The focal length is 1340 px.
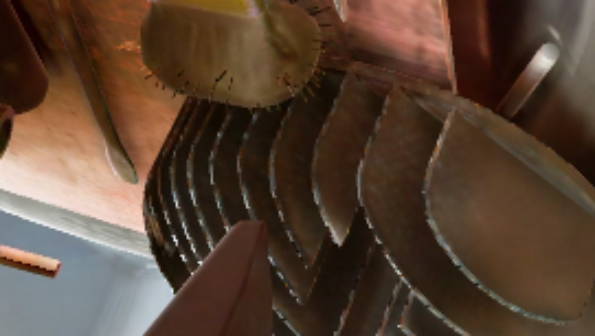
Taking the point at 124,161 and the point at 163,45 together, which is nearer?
the point at 163,45

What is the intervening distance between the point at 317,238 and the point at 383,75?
43mm

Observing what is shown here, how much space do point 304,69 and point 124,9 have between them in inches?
3.23

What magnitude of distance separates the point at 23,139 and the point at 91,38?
109 millimetres

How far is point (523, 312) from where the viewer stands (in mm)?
331

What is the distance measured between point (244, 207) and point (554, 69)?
0.300 ft

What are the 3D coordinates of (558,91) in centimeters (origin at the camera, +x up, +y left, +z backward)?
(2.1, -7.1, -35.9)

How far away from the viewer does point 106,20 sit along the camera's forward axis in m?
0.383

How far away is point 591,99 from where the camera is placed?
0.346 meters

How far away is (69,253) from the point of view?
119.6cm

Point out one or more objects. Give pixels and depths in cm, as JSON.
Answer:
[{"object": "thin rounded rod", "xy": [547, 51], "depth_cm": 34.7}]

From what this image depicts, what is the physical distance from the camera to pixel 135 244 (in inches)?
22.89

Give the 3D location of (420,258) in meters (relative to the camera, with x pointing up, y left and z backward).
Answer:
(-0.022, -0.030, -0.326)

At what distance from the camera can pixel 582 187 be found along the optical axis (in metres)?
0.340

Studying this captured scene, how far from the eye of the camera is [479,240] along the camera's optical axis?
0.326 m

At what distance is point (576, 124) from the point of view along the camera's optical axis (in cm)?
36.0

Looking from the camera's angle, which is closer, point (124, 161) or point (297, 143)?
point (297, 143)
